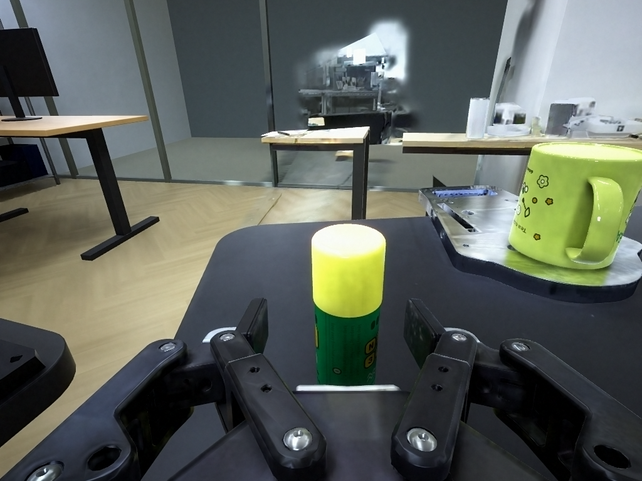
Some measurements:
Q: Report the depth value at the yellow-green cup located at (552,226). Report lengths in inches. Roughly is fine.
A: The depth is 11 in.
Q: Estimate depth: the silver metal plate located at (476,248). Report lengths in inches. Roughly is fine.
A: Approximately 13 in.
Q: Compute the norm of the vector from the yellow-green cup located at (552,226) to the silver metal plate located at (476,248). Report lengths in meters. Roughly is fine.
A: Close to 0.07 m.
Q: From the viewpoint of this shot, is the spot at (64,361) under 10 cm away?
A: No.
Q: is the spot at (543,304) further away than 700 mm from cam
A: No.
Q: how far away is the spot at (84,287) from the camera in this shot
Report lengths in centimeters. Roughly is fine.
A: That's 166 cm.
